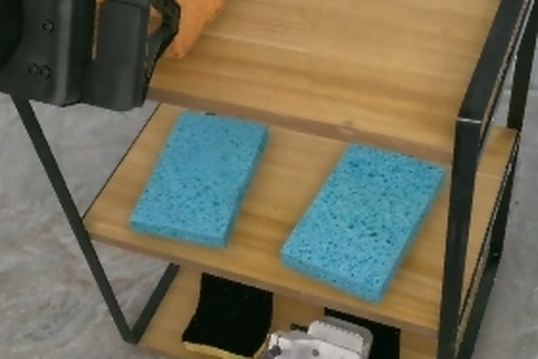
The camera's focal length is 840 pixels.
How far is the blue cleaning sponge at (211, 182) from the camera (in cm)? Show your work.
Real size ≈ 7.6 cm
Endpoints: (157, 161), (245, 196)
Size in the image = √((245 - 157)² + (196 - 161)²) = 95 px
Depth = focal length · real size / size in the image = 840 · 7.6 / 95 = 67.2 cm
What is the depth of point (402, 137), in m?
0.429
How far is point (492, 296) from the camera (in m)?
0.766
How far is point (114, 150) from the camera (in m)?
0.945
